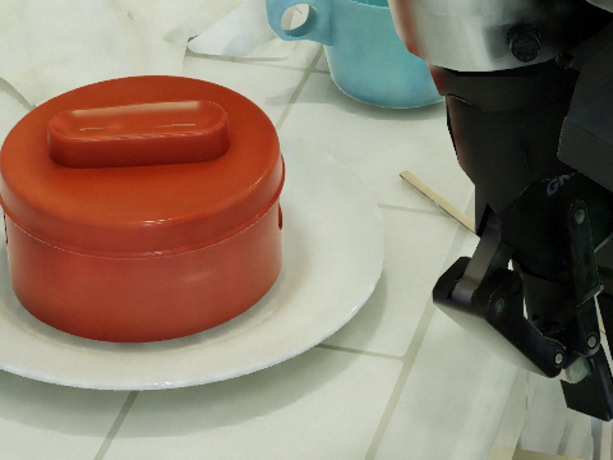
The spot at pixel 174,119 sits 1079 mm from the camera.
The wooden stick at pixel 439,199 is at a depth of 1168 mm.
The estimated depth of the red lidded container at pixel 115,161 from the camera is 1068 mm.
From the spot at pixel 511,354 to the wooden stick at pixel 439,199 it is 223 mm.
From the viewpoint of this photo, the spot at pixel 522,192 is 921 mm away.
